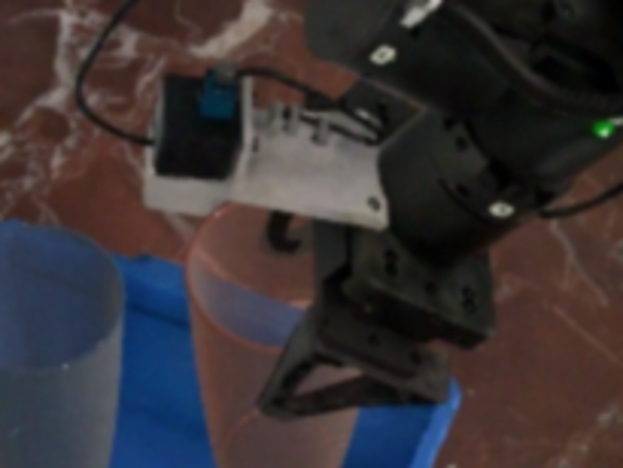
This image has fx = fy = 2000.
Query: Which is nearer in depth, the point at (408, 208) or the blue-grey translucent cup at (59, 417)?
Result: point at (408, 208)
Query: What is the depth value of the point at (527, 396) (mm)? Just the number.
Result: 1043
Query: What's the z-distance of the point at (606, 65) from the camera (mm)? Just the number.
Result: 701
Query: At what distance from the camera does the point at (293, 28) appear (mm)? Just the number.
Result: 1198
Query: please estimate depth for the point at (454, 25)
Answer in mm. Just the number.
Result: 662
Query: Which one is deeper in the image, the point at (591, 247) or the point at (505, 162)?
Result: point at (591, 247)
